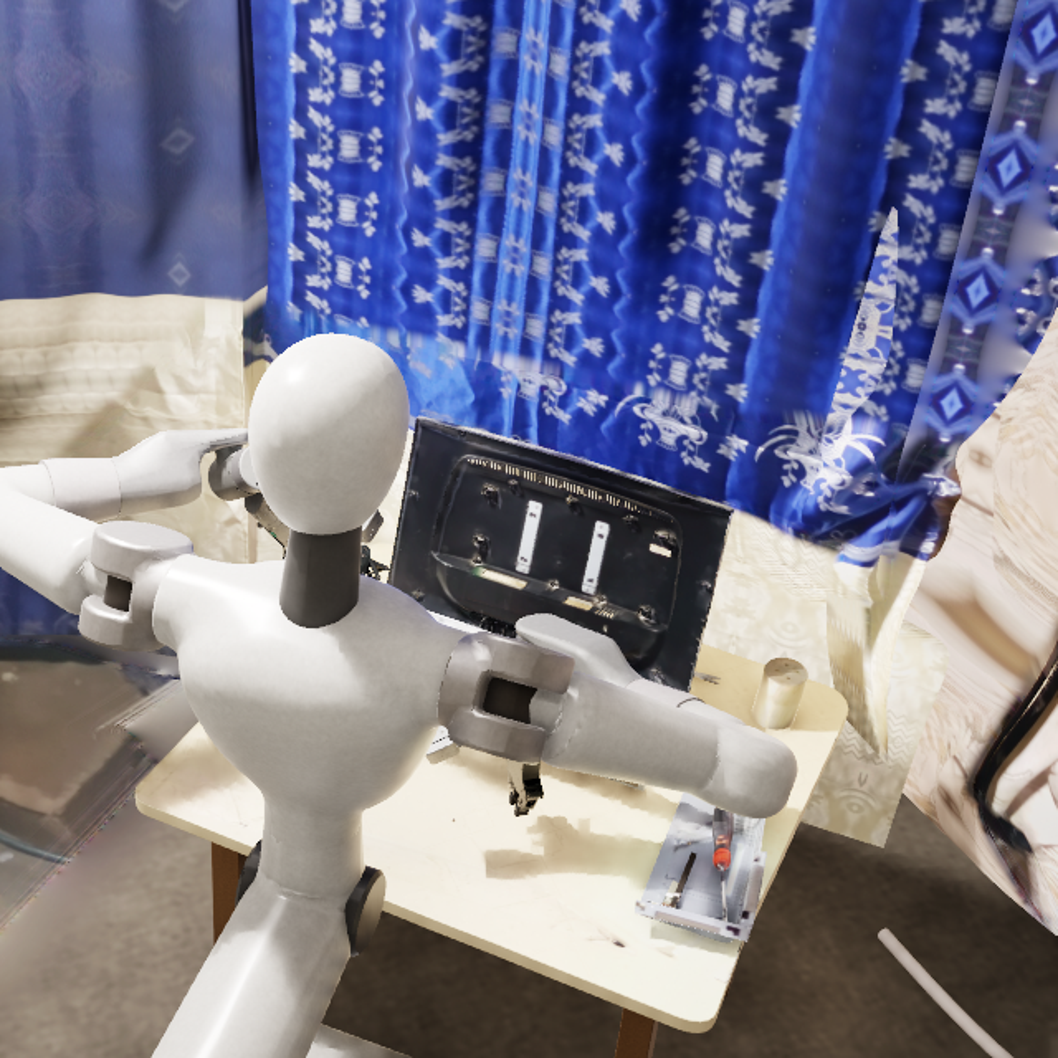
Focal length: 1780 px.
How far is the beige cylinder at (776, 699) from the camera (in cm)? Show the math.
Physical size ≈ 10.8 cm
Edges: (768, 728), (790, 658)
Apparent size = sqrt((790 - 768)^2 + (728 - 658)^2) = 73 px
Distance = focal length * physical size / apparent size = 1780 * 10.8 / 73 = 263.3 cm
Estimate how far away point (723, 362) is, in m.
2.39
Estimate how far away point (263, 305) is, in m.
2.70
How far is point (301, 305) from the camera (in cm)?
266.2
